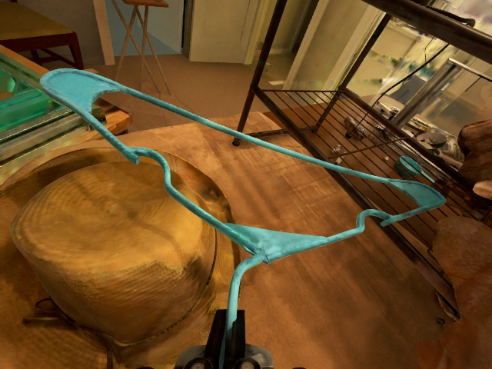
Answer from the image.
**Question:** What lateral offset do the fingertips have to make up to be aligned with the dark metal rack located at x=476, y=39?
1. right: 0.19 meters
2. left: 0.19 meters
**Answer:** 1. right: 0.19 meters

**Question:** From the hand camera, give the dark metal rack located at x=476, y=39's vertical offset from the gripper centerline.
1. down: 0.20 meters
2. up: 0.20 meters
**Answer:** 2. up: 0.20 meters

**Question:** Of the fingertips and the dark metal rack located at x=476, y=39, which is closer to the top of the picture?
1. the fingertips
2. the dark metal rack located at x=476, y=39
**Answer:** 2. the dark metal rack located at x=476, y=39

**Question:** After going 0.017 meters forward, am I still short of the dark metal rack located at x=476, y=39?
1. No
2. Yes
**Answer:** 2. Yes

